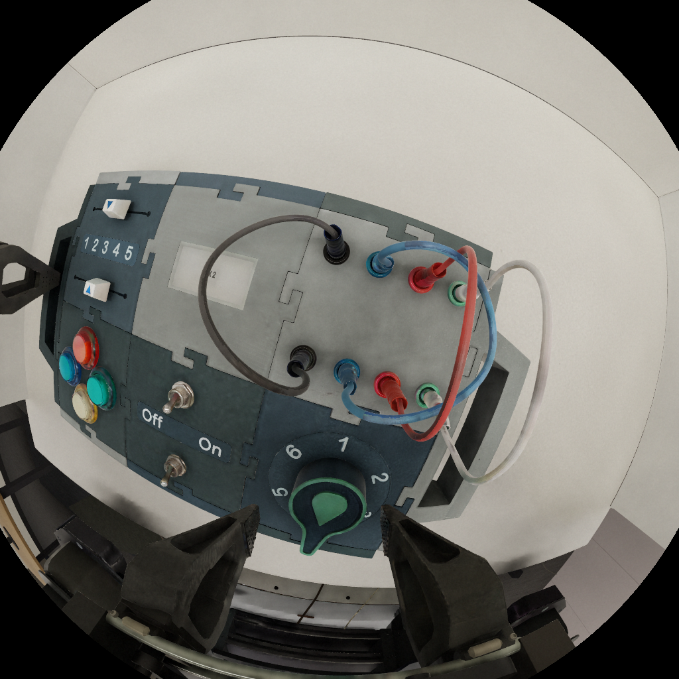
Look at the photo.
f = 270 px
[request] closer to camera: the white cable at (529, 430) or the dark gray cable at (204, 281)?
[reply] The white cable.
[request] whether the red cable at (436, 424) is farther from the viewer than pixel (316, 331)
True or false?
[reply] False.
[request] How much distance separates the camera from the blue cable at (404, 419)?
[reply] 7.3 centimeters.
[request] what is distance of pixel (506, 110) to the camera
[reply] 19.5 centimeters.
